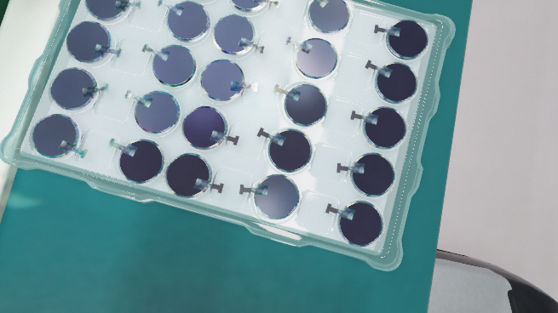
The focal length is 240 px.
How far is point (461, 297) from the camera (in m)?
0.621
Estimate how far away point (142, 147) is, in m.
0.243
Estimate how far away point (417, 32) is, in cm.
26.2
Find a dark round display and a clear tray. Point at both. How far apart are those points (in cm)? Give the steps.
Dark round display: at (376, 179), depth ≈ 24.6 cm
Clear tray: at (333, 187), depth ≈ 24.5 cm
Gap across the image ≈ 4.4 cm
Depth gap = 24.6 - 24.5 = 0.1 cm
Straight-line distance = √(gap across the image² + depth gap²) = √(4.4² + 0.1²) = 4.4 cm
